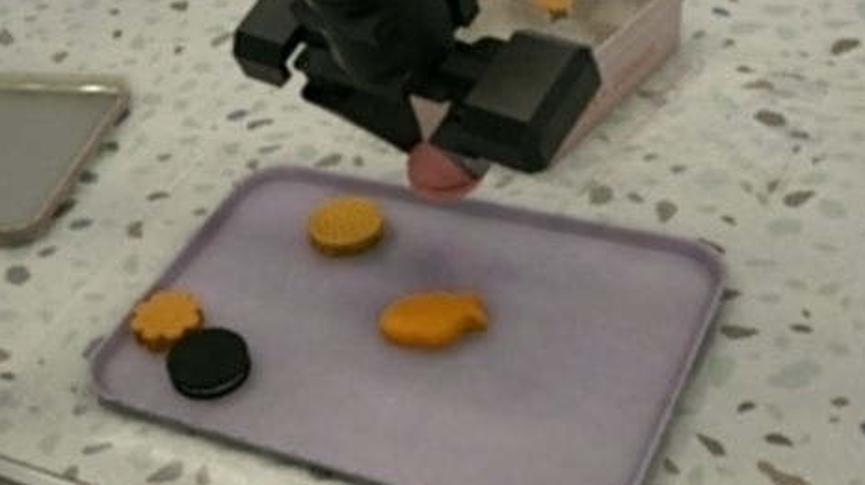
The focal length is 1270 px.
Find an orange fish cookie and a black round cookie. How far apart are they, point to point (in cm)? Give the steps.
Orange fish cookie: at (425, 324), depth ≈ 67.8 cm
Black round cookie: at (199, 363), depth ≈ 68.6 cm
Gap across the image ≈ 12.3 cm
Depth gap = 68.6 − 67.8 = 0.8 cm
Distance = √(gap across the image² + depth gap²) = √(12.3² + 0.8²) = 12.3 cm
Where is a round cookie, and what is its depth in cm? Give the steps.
Location: (346, 225)
Opposite edges: (307, 227), (385, 227)
Apparent span = 385 − 307 = 78 px
Actual span ≈ 4.6 cm
Depth = focal length × actual span ÷ apparent span = 1270 × 4.6 ÷ 78 = 74.9 cm
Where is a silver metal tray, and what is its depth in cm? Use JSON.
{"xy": [6, 131], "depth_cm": 91.9}
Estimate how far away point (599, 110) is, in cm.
79.9
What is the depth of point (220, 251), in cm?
77.4
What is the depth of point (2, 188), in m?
0.865
